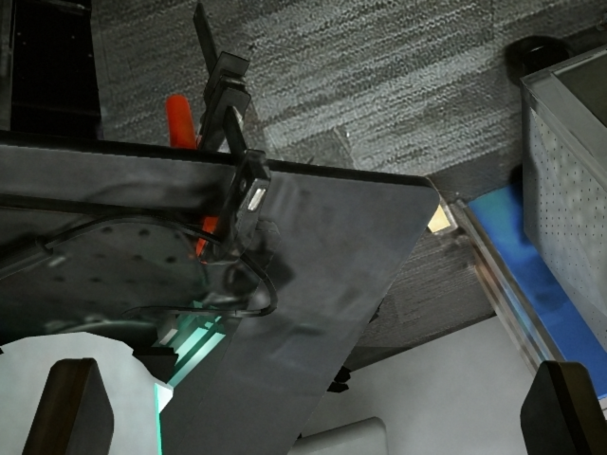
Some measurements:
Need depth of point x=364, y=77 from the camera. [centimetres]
144.1

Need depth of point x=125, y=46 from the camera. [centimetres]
125.8

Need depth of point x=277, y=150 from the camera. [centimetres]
151.8

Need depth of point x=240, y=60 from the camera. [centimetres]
52.2

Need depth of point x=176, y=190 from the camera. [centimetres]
48.4

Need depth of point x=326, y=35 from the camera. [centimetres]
134.8

